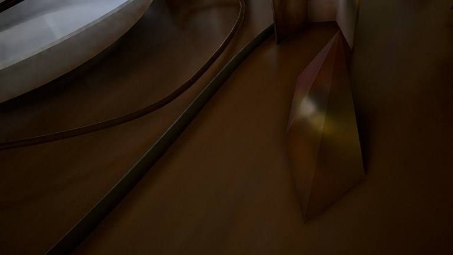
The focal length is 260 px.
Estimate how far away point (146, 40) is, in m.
0.168
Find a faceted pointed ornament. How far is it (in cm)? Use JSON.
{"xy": [318, 107], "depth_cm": 8.4}
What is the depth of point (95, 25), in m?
0.115
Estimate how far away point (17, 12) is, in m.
0.236
